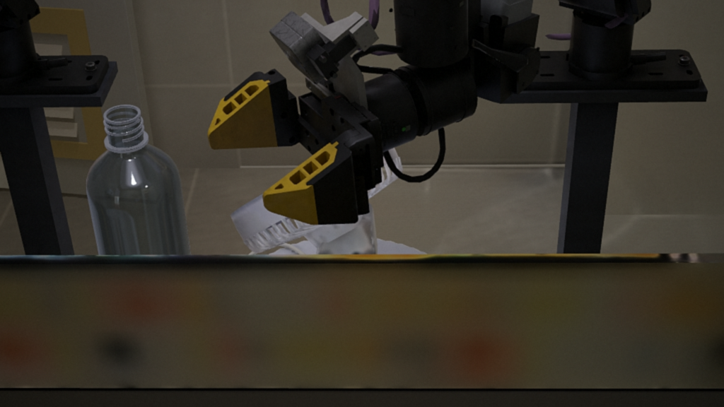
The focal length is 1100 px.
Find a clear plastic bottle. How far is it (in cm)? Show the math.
Position in the image: (122, 179)
Edges: (86, 189), (180, 176)
Size in pixels = √((180 − 86)² + (189 − 176)²) = 95 px
Real size ≈ 6.5 cm
Distance = focal length × real size / size in pixels = 1100 × 6.5 / 95 = 75.3 cm
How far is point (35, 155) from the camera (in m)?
1.20
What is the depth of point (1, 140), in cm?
118.4
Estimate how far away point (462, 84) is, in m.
0.86
